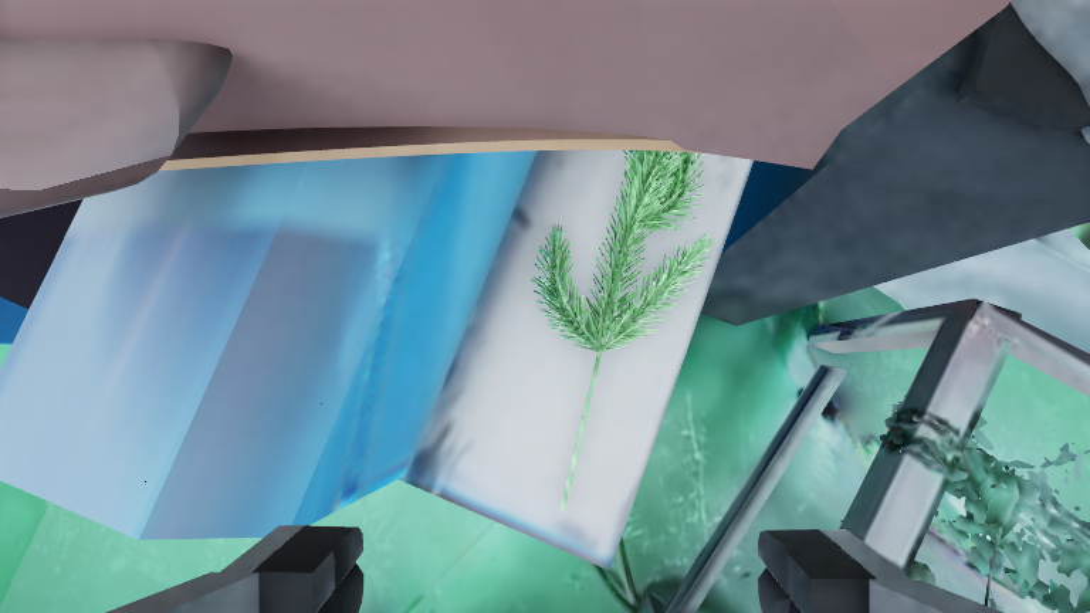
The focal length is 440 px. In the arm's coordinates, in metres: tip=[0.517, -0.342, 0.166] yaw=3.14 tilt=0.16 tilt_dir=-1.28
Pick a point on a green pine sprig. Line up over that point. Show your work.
Green pine sprig: pixel (652, 212)
Where the gripper would land: (573, 433)
Offset right in the image ≈ 0.049 m
Offset up in the image ≈ 0.127 m
Image right, in the arm's axes = (cos(yaw), sin(yaw)) = (cos(3.14), sin(3.14)) = (-1.000, 0.002)
Image up, in the arm's axes = (-sin(yaw), cos(yaw)) = (-0.002, -1.000)
Move = offset right × image right + offset up × image up = 0.049 × (-1.000, 0.002) + 0.127 × (-0.002, -1.000) = (-0.049, -0.127) m
Target = tip + move = (0.517, -0.342) + (-0.049, -0.127) = (0.468, -0.469) m
Distance to move = √((-0.049)² + (-0.127)²) = 0.136 m
Already lined up (within 0.02 m)? 0.136 ≥ 0.02, so no
